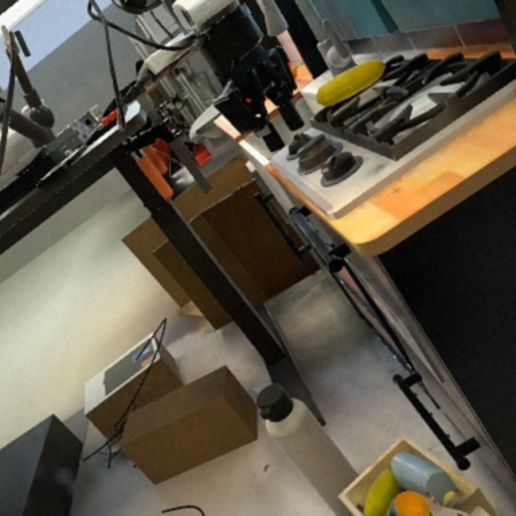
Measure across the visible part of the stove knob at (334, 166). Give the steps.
Actual span ≈ 3.5 cm
Opposite edges: (322, 173), (354, 157)
Span in the image = √((354 - 322)² + (173 - 157)²) = 36 px
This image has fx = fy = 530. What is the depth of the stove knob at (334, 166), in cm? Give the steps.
Distance = focal length × actual span / span in the image = 530 × 3.5 / 36 = 51.5 cm
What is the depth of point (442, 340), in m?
0.521
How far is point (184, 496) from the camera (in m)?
1.206
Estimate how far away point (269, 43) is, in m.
1.366
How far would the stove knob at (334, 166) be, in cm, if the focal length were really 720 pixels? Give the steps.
Distance = focal length × actual span / span in the image = 720 × 3.5 / 36 = 70.0 cm
